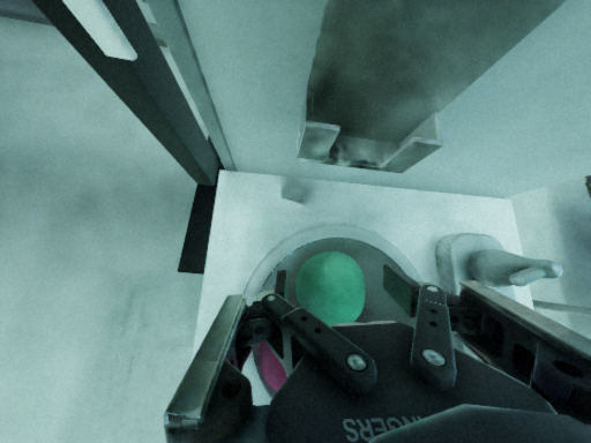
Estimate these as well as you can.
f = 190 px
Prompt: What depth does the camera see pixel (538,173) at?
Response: ~15.3cm

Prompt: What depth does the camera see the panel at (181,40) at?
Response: ~7.0cm

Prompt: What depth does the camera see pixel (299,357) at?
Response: ~8.8cm

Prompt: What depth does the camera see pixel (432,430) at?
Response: ~3.0cm

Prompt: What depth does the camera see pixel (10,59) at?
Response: ~60.6cm

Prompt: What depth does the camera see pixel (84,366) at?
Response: ~47.3cm

